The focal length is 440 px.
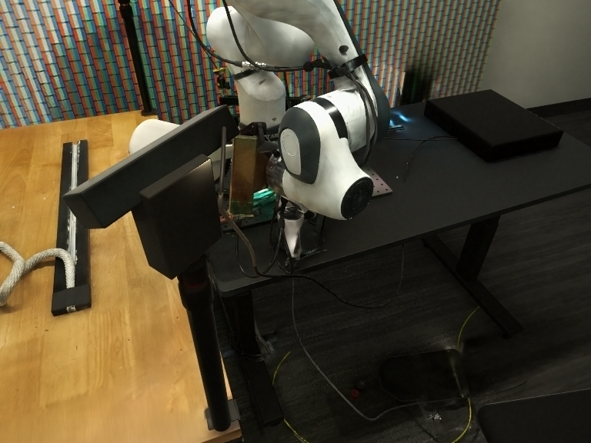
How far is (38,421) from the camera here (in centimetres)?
69.3

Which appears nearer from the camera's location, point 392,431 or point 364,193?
point 364,193

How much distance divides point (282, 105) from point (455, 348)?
3.829 ft

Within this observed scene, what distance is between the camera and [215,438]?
2.223 ft

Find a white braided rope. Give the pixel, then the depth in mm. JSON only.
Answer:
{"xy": [18, 265], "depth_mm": 856}

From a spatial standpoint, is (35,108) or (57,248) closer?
(57,248)

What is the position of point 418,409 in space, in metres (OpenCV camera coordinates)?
(0.413, 0.633, 1.468)

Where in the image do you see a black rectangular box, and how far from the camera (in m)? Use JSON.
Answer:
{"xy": [476, 113], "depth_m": 1.391}

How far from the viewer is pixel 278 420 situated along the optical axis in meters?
1.356

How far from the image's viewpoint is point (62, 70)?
1.594 metres

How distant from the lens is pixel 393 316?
5.775ft

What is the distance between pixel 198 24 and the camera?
1.679m

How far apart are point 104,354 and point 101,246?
0.300 metres

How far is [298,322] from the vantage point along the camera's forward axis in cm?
173.3

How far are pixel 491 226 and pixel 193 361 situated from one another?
1.237 m

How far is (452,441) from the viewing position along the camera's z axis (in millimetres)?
1390

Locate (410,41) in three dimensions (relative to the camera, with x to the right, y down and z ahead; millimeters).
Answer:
(546, -853, 2072)

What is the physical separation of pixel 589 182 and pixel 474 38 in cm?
129.1

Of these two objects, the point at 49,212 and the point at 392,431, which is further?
the point at 392,431
